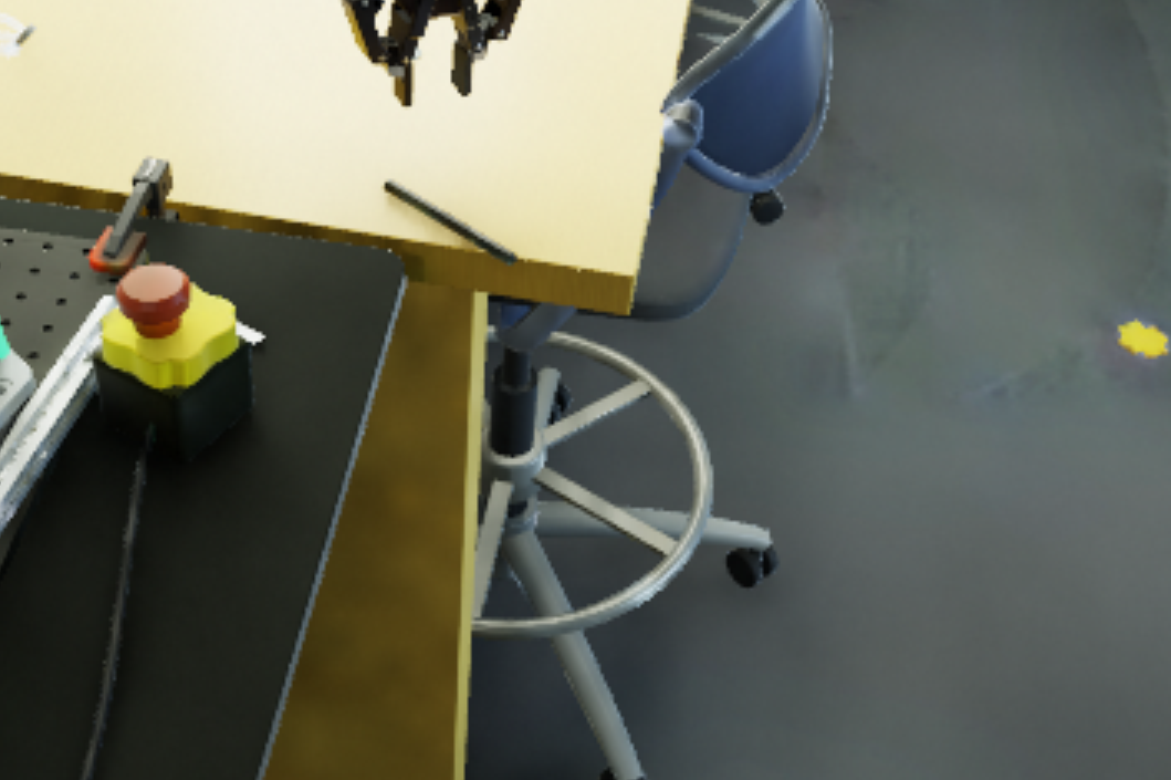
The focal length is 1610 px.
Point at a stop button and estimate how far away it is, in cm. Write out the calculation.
Pixel: (207, 376)
Opposite edges: (100, 323), (251, 408)
Size in the image = √((251 − 100)² + (408 − 323)²) = 173 px
Real size ≈ 10.9 cm
Depth = focal length × real size / size in the image = 1610 × 10.9 / 173 = 101.4 cm
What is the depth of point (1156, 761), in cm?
213.0
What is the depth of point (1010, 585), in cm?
230.9
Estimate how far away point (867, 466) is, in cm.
243.5
